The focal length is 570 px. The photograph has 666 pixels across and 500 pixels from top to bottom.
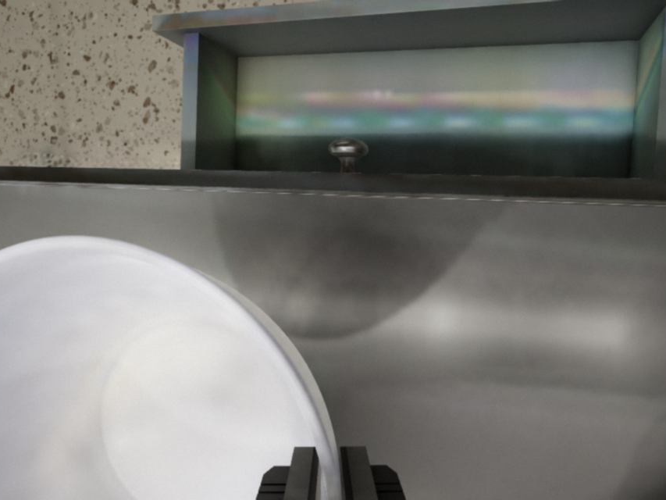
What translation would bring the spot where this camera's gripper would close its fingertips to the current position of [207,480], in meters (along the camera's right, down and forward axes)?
(-0.041, 0.015, 0.045)

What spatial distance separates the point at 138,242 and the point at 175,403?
0.098m

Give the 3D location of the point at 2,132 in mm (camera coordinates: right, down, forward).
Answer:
(-778, -277, 1335)

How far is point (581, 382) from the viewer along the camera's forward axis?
212 millimetres

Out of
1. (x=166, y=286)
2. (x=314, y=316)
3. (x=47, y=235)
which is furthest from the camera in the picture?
(x=47, y=235)

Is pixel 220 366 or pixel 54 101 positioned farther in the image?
pixel 54 101

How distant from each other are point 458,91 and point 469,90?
12mm

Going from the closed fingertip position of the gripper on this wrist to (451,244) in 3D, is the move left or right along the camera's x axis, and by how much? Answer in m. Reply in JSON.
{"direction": "right", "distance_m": 0.047}

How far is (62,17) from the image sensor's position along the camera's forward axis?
4.182 feet

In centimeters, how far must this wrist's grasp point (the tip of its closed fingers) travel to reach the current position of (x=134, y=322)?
8.7

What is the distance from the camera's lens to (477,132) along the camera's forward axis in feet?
2.156

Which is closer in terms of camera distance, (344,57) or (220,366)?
(220,366)

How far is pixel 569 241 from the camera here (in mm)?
211

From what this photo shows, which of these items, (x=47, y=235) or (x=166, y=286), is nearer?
(x=166, y=286)

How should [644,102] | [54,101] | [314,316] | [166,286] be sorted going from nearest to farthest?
[166,286]
[314,316]
[644,102]
[54,101]

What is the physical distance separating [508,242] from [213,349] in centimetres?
11.6

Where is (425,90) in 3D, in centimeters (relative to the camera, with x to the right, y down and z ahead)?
(10.8, -18.8, 67.2)

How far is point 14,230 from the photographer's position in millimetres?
282

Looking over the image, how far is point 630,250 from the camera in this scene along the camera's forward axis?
0.673ft

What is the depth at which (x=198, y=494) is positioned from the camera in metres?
0.188

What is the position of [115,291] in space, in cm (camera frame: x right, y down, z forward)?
(-6.6, 1.2, 17.1)

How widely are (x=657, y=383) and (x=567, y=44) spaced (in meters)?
0.522

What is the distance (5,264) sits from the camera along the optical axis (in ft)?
0.447

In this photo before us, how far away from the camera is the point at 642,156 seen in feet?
1.849

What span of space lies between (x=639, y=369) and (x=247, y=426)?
5.52 inches

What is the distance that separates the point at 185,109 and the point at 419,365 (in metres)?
0.511

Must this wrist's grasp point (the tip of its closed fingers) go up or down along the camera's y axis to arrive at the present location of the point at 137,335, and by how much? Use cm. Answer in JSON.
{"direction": "up", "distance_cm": 3.3}
